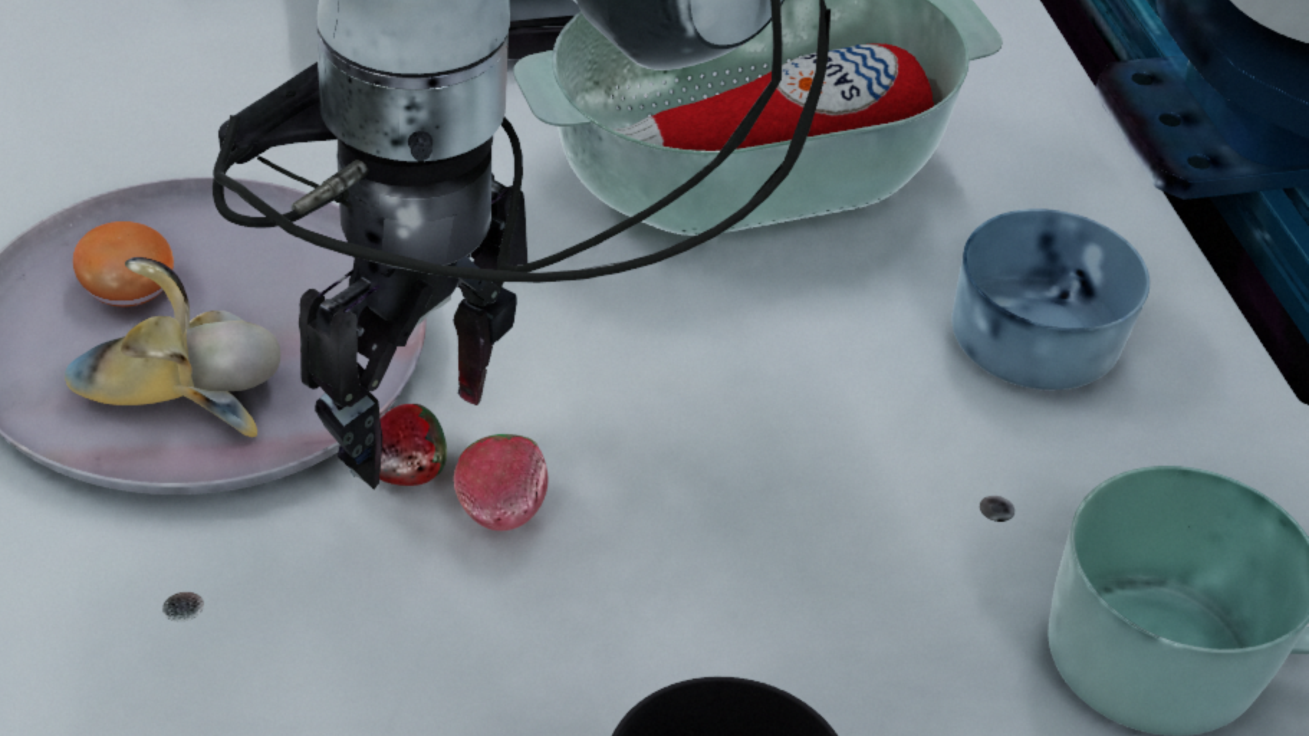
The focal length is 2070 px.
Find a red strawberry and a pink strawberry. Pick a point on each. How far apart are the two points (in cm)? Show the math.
Red strawberry: at (417, 430), depth ≈ 112.4 cm
Pink strawberry: at (493, 477), depth ≈ 109.8 cm
Offset in the image plane ≈ 5.0 cm
Depth offset = 112.4 - 109.8 = 2.6 cm
Distance = sqrt(offset in the image plane^2 + depth offset^2) = sqrt(5.0^2 + 2.6^2) = 5.6 cm
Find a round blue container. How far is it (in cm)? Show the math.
Position in the image: (1013, 286)
Opposite edges: (958, 277), (1135, 321)
Span in pixels = sqrt((1135 - 958)^2 + (321 - 277)^2) = 182 px
True span ≈ 10.5 cm
Distance = focal length * true span / span in pixels = 2070 * 10.5 / 182 = 119.4 cm
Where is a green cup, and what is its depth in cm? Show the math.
Position in the image: (1197, 618)
Opposite edges: (1178, 465), (1178, 735)
Span in pixels = 735 - 465 = 270 px
True span ≈ 14.0 cm
Distance = focal length * true span / span in pixels = 2070 * 14.0 / 270 = 107.3 cm
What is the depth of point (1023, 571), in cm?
112.6
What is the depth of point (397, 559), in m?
1.112
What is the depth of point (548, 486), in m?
1.154
